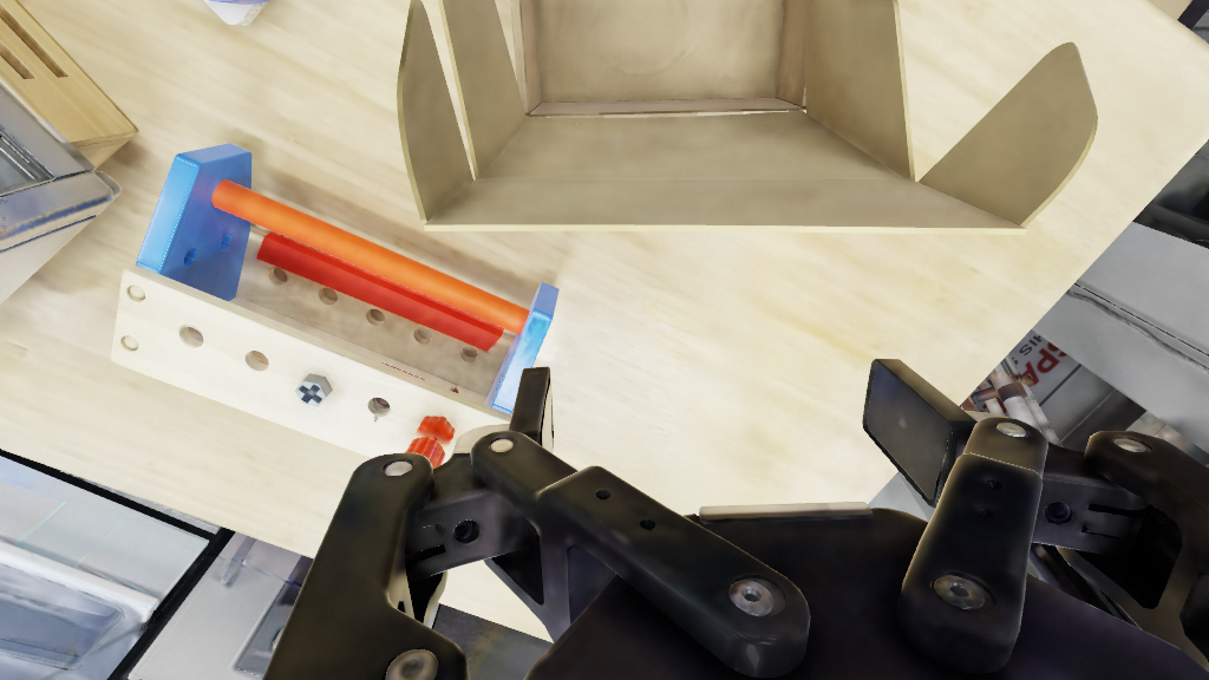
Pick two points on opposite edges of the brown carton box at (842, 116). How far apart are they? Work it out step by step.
Physical size ≈ 20.7 cm
Edges: (397, 114), (1097, 118)
Size in the image = √((1097 − 397)² + (118 − 114)²) = 700 px
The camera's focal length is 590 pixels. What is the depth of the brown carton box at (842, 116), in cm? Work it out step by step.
Distance from the camera = focal length × physical size / size in the image = 590 × 20.7 / 700 = 17.4 cm
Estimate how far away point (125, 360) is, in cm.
37.5
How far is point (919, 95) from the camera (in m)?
0.410
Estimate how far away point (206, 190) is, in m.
0.368
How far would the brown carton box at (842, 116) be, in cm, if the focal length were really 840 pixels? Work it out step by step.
Distance from the camera = focal length × physical size / size in the image = 840 × 20.7 / 700 = 24.8 cm
